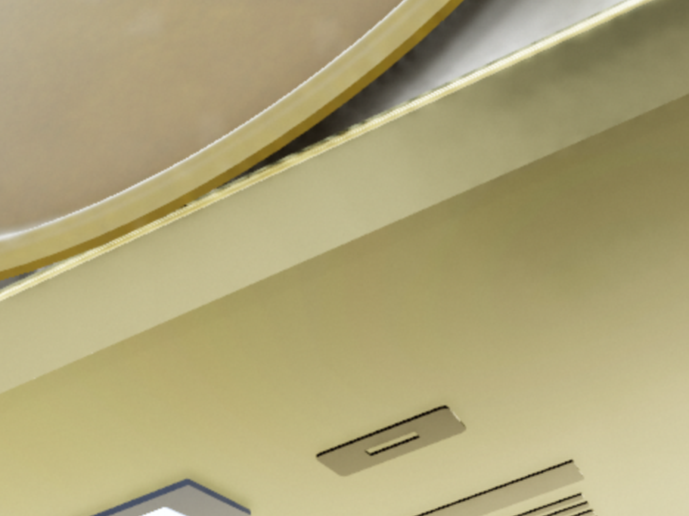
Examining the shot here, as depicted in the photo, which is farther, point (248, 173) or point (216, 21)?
point (216, 21)

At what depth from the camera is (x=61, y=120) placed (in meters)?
0.24

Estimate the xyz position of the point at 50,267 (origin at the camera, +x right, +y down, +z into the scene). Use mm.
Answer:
(-73, 2, 219)

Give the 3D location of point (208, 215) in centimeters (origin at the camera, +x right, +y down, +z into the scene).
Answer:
(-3.3, -1.0, 21.4)

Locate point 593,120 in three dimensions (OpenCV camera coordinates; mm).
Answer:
(61, -34, 216)

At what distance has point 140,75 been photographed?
0.766ft

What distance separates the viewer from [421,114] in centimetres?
20.1

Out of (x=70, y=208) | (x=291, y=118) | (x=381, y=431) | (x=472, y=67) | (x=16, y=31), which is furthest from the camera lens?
(x=381, y=431)

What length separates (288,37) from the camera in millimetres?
218

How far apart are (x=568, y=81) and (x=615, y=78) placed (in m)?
0.01

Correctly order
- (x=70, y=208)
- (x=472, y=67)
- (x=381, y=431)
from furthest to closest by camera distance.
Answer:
(x=381, y=431) > (x=70, y=208) > (x=472, y=67)

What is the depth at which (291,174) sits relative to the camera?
0.21m

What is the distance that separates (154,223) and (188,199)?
0.124ft

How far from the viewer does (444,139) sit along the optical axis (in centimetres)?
21.0

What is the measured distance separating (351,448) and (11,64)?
0.685ft

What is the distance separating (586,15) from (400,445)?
0.788 feet

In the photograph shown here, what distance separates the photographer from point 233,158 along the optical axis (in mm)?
175

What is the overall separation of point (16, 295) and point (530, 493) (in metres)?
0.34

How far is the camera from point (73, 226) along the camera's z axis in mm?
183

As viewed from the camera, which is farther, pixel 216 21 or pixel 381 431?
pixel 381 431

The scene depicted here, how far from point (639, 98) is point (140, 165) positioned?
0.403 feet

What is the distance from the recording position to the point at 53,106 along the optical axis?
242 millimetres

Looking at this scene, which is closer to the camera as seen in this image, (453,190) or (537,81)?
(537,81)
